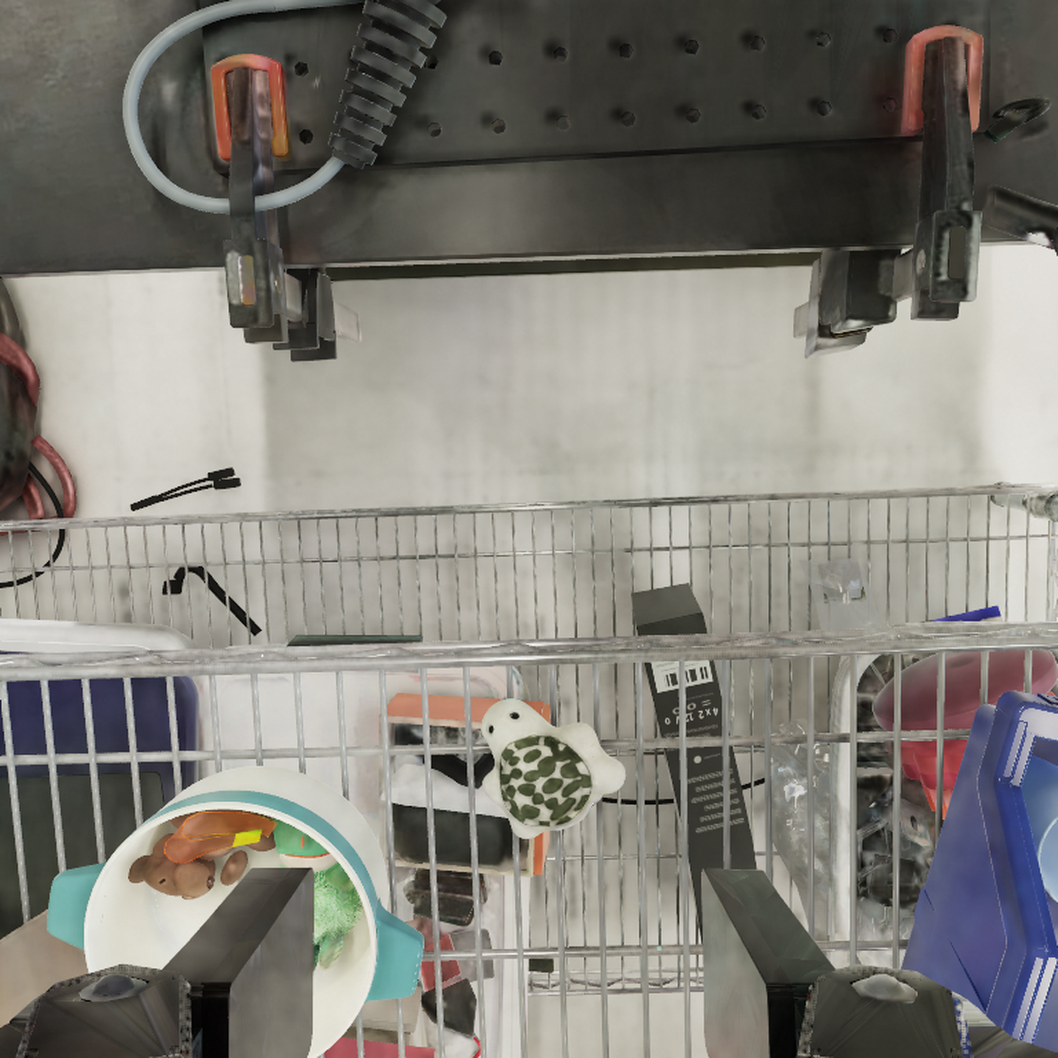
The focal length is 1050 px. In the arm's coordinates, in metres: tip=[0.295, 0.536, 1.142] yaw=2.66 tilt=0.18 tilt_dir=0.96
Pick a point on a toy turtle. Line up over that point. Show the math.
Toy turtle: at (535, 751)
Where the gripper would land: (547, 445)
Gap right in the image: about -0.003 m
Gap up in the image: about -0.094 m
Image right, in the arm's axes = (cos(yaw), sin(yaw)) = (cos(2.66), sin(2.66)) = (-0.886, 0.463)
Image up, in the arm's axes = (-sin(yaw), cos(yaw)) = (-0.463, -0.886)
Move = gap right * image right + gap up * image up = -0.003 * (-0.886, 0.463) + (-0.094) * (-0.463, -0.886) = (0.046, 0.082) m
Goal = tip + move = (0.295, 0.536) + (0.046, 0.082) = (0.341, 0.618) m
Distance to move = sqrt(0.046^2 + 0.082^2) = 0.094 m
Lined up before the move (within 0.02 m)? 0.094 >= 0.02, so no
